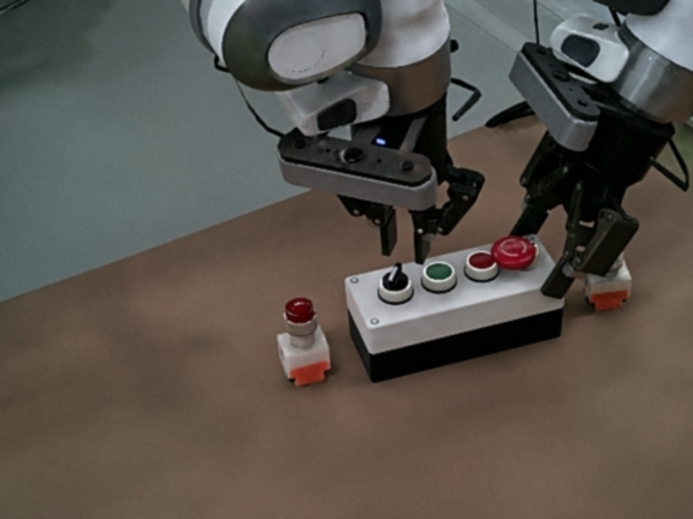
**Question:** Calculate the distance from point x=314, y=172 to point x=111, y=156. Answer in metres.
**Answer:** 1.77

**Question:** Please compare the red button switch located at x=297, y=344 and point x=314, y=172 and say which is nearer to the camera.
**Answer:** point x=314, y=172

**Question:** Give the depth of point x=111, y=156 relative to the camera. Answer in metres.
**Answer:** 2.82

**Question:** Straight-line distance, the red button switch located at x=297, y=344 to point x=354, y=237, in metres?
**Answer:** 0.21

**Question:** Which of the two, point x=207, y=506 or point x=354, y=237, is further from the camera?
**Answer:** point x=354, y=237

